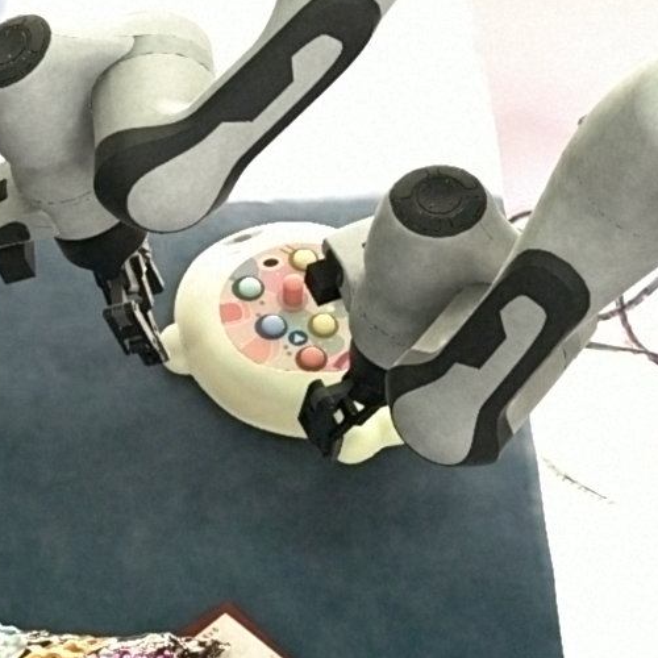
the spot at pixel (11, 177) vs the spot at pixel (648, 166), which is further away Probably the spot at pixel (11, 177).
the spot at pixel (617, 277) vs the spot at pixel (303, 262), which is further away Probably the spot at pixel (303, 262).
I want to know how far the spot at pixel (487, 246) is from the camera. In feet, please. About 8.6 ft.
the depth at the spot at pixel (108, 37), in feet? Its depth is about 8.8 ft.
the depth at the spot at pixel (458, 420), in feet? 8.5 ft or so.
